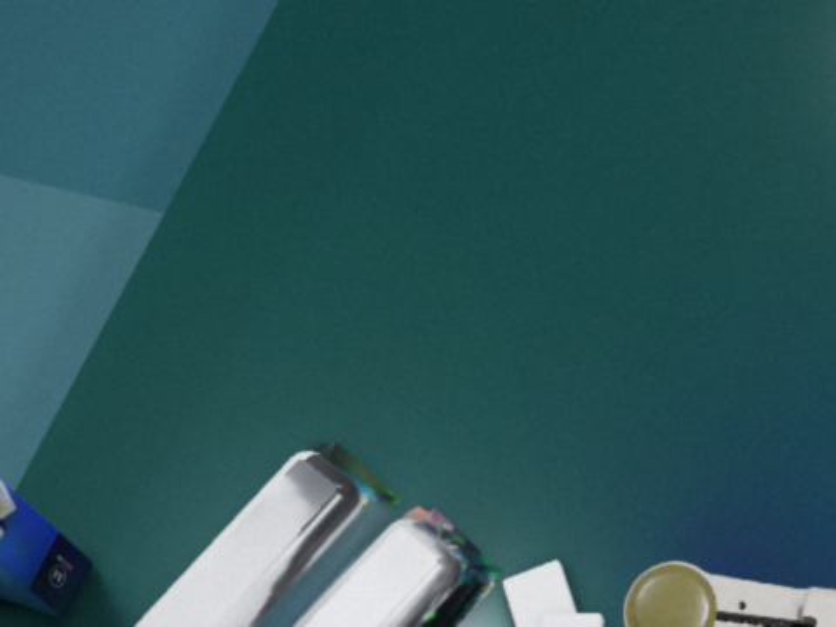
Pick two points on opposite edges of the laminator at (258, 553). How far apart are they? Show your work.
Actual size ≈ 12.5 cm
Edges: (228, 525), (311, 602)
Size in pixels = √((311 − 228)² + (602 − 525)²) = 113 px
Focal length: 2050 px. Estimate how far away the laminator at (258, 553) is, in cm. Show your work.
Depth = focal length × actual size ÷ size in pixels = 2050 × 12.5 ÷ 113 = 226.8 cm
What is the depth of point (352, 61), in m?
2.613
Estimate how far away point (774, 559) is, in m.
2.132
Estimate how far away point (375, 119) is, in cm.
255.7
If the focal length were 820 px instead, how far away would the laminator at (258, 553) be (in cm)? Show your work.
Depth = focal length × actual size ÷ size in pixels = 820 × 12.5 ÷ 113 = 90.7 cm
